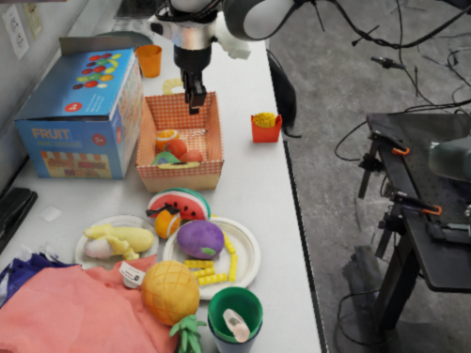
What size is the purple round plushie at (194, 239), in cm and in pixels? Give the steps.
Actual span ≈ 8.7 cm
Opposite edges: (176, 239), (224, 239)
Apparent span = 224 - 176 = 48 px
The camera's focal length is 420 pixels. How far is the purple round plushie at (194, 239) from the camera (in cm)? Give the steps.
Distance from the camera = focal length × actual span / apparent span = 420 × 8.7 / 48 = 76.1 cm
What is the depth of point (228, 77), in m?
1.294
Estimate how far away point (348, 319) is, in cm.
160.0
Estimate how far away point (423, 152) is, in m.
1.090
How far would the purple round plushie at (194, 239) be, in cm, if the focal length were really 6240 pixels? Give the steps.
Distance from the camera = focal length × actual span / apparent span = 6240 × 8.7 / 48 = 1131.0 cm
